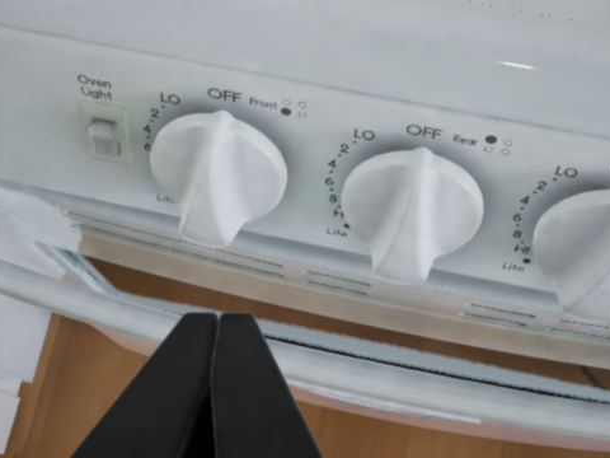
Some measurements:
(1) Which is the far one, the stove knob seen at x=392, y=205 or pixel x=9, y=313? Use a full sentence.
Solution: Comparing pixel x=9, y=313 and the stove knob seen at x=392, y=205, the more distant object is pixel x=9, y=313.
(2) Which is the far one, pixel x=209, y=300 or pixel x=372, y=164? Use a full sentence.
Solution: Comparing pixel x=372, y=164 and pixel x=209, y=300, the more distant object is pixel x=209, y=300.
(3) What is the distance between the camera and the small light switch seen at x=107, y=135 in m? Use a full sentence.
Solution: The distance between the camera and the small light switch seen at x=107, y=135 comes out to 0.343 m.
(4) What is the distance between the camera and pixel x=412, y=43 in m? Tell me briefly.
Solution: Pixel x=412, y=43 lies at roughly 0.293 m from the camera.
(5) Say how far the small light switch seen at x=107, y=135 is from the stove knob seen at x=392, y=205. Answer in m. Use a full sentence.
Solution: The distance separating the small light switch seen at x=107, y=135 and the stove knob seen at x=392, y=205 is roughly 0.109 m.
